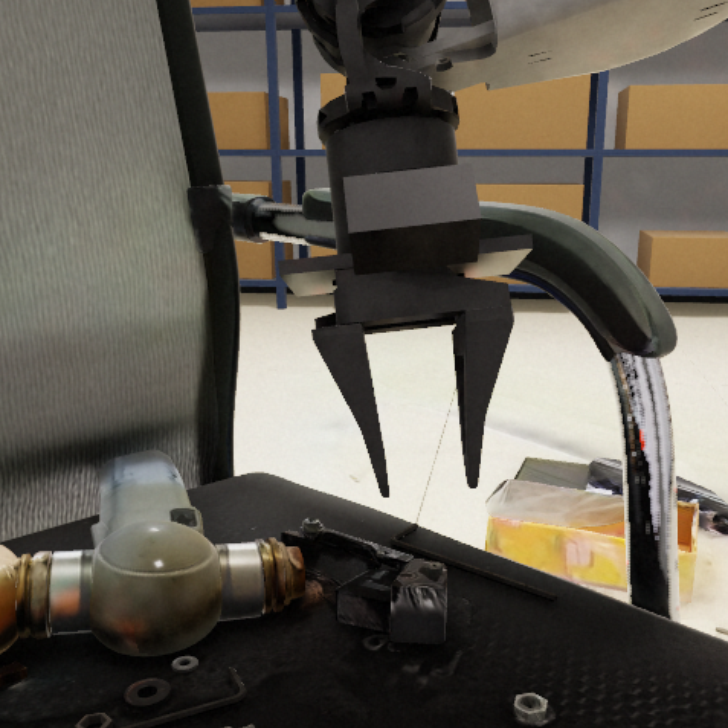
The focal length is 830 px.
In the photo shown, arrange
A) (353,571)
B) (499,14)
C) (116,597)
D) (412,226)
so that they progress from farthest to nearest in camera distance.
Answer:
1. (353,571)
2. (116,597)
3. (499,14)
4. (412,226)

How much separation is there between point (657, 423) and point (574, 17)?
0.637 feet

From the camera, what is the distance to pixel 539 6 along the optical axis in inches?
13.06

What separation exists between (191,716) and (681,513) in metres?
1.300

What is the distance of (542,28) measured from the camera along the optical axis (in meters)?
0.339

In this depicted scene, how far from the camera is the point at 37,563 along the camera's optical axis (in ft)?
1.285

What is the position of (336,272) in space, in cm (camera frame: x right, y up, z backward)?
(-1.1, 3.6, -33.8)

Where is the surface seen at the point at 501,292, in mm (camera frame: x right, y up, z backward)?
(55, 29, -336)

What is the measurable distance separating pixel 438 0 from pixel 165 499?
0.321m

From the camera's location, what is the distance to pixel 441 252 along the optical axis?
27.9cm

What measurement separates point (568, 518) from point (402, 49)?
1.160 m

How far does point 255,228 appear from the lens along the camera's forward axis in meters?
0.633

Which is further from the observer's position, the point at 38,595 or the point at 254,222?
the point at 254,222

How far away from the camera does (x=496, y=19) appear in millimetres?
336

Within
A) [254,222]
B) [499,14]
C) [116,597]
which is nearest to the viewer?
[499,14]

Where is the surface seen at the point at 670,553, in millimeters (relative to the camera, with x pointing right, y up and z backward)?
(159, -98, -421)

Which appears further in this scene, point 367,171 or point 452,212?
point 367,171

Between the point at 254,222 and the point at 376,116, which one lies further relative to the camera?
the point at 254,222

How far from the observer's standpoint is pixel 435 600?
388 mm

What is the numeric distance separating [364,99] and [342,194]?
1.50 inches

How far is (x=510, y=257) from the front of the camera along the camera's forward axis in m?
0.351

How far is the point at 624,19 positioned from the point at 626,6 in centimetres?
1.2

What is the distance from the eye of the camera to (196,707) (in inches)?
13.59
